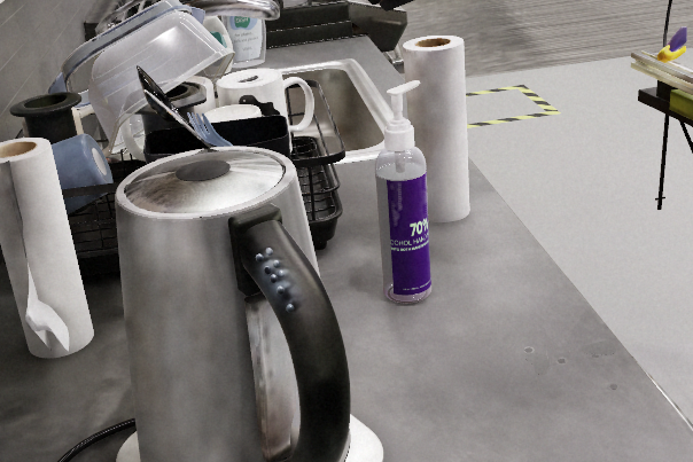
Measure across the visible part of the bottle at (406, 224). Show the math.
Physical span ≈ 4.6 cm
Edge pixels: (378, 226), (427, 224)
Apparent span = √((427 − 378)² + (226 − 224)²) = 49 px
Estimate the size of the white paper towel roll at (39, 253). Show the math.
Physical span ≈ 21.3 cm
Edge pixels: (11, 140), (65, 356)
Apparent span = √((65 − 11)² + (356 − 140)²) = 223 px
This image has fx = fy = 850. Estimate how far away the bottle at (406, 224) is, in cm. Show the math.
Depth = focal length × physical span ÷ apparent span = 850 × 4.6 ÷ 49 = 79.8 cm
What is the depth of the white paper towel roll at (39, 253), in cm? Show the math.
Depth = focal length × physical span ÷ apparent span = 850 × 21.3 ÷ 223 = 81.2 cm
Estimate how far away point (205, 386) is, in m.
0.533
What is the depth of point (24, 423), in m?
0.729
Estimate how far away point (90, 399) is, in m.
0.749
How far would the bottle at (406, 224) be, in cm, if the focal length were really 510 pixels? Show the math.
Depth = focal length × physical span ÷ apparent span = 510 × 4.6 ÷ 49 = 47.9 cm
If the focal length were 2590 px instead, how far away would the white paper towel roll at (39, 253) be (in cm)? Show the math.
Depth = focal length × physical span ÷ apparent span = 2590 × 21.3 ÷ 223 = 247.4 cm
